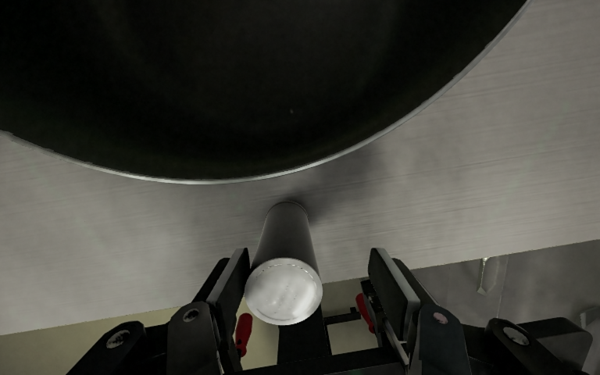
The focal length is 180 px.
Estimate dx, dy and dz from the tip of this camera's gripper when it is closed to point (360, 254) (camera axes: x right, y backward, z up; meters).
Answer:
(0.059, -0.080, -0.031)

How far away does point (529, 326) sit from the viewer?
20.2cm

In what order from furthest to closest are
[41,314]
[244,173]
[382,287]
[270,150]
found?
[41,314] > [270,150] > [382,287] > [244,173]

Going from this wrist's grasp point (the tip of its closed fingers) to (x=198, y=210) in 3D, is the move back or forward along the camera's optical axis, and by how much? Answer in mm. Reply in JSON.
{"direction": "forward", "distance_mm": 59}

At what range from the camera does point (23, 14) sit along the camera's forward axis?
0.312ft

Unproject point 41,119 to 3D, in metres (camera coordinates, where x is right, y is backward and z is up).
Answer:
(-0.097, -0.070, 0.025)

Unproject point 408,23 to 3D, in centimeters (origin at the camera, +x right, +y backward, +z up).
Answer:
(7.2, -12.2, 10.8)

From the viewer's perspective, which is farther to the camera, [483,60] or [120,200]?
[120,200]

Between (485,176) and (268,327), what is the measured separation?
1.70m

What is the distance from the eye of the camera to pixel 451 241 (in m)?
0.20

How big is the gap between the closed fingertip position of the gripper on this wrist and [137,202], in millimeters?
168

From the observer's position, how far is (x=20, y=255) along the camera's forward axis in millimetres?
182

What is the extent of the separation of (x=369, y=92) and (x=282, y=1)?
91mm

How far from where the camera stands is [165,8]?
13.1 cm

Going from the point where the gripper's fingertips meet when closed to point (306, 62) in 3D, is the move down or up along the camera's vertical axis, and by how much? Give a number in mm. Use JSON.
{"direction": "up", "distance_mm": 137}

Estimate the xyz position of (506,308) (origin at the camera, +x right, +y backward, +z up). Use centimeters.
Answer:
(59.4, -53.2, -34.7)

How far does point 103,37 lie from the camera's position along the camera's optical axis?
12.8 centimetres

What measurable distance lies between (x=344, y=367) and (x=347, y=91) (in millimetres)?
269

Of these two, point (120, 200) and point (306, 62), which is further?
point (120, 200)

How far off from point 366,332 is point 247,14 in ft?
6.34

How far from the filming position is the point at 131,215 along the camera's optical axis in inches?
6.90

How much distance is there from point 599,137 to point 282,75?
29.7cm

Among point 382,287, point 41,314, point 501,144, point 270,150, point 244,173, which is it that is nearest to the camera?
point 244,173

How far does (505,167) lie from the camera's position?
0.580 ft

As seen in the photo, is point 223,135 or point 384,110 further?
point 223,135

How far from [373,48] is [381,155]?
0.08 meters

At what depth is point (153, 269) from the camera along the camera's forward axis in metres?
0.19
